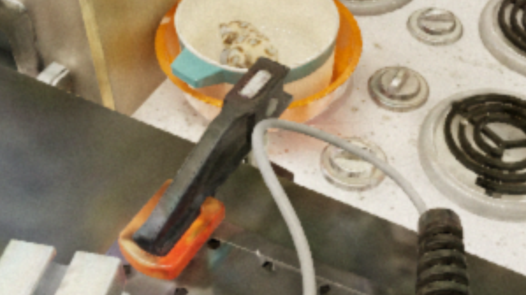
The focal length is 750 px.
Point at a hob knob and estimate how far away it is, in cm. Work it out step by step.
Position in the image: (428, 18)
Opposite edges: (416, 21), (455, 21)
Apparent span = 455 - 416 = 39 px
True span: about 3.6 cm
Distance from the camera = focal length * true span / apparent span = 750 * 3.6 / 39 = 69.2 cm
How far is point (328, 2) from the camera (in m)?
0.597
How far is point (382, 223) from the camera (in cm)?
34.0
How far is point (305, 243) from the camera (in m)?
0.278
